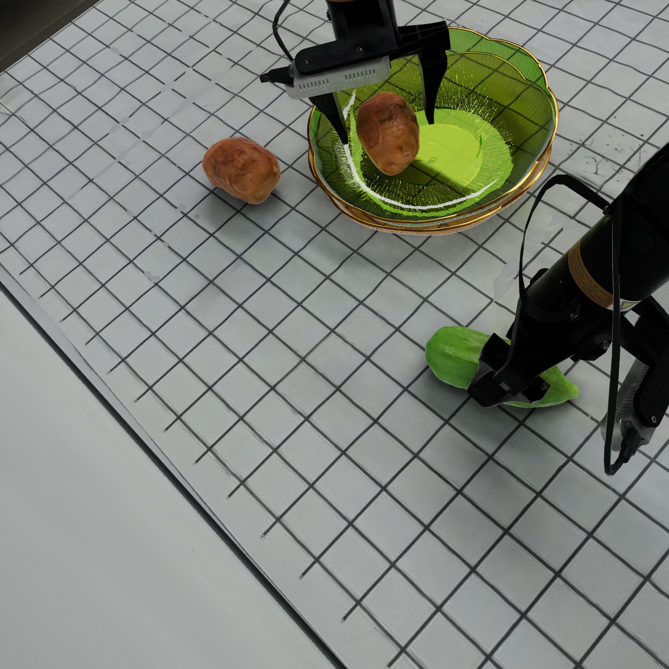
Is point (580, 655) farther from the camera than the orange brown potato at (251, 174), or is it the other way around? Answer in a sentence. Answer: The orange brown potato at (251, 174), it's more distant.
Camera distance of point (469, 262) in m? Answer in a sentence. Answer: I'd say 0.681 m.
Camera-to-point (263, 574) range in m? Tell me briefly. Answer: Roughly 0.573 m.
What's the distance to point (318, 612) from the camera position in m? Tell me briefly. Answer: Depth: 0.549 m.
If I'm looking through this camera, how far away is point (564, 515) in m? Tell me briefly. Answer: 0.547 m or so.
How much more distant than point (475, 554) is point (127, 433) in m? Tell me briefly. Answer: Roughly 0.132 m.
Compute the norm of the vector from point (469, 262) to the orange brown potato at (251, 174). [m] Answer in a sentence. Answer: It comes to 0.239 m.
